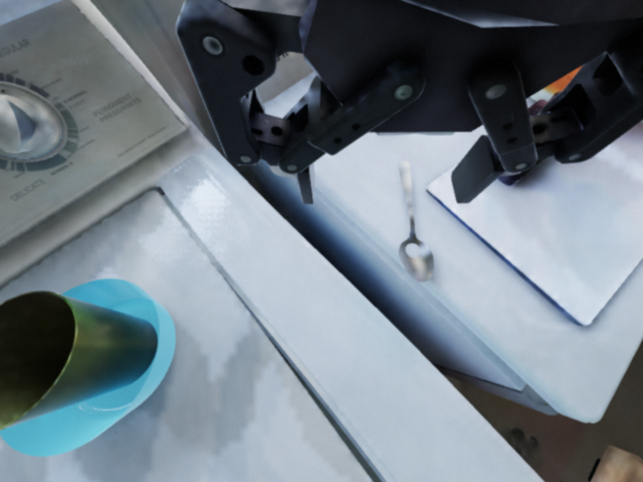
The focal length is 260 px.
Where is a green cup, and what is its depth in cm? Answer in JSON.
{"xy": [37, 334], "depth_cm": 19.4}
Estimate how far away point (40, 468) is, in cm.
20.6
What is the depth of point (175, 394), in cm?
22.7
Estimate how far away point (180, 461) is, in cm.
20.6
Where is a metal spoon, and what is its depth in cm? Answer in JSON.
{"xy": [424, 264], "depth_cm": 26.6}
